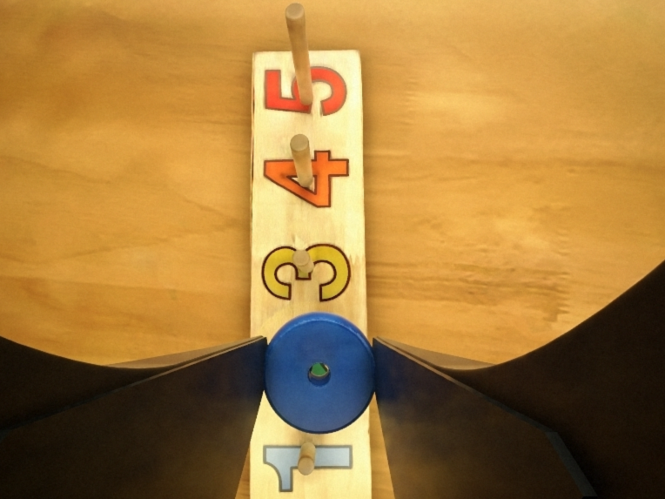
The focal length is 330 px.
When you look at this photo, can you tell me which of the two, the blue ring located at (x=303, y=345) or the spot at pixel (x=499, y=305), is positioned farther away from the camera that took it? the spot at pixel (x=499, y=305)
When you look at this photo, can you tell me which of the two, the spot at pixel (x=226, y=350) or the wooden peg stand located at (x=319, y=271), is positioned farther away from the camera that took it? the wooden peg stand located at (x=319, y=271)
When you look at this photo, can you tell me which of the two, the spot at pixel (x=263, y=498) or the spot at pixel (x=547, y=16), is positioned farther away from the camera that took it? the spot at pixel (x=547, y=16)
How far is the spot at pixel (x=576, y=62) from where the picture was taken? approx. 17.6 centimetres
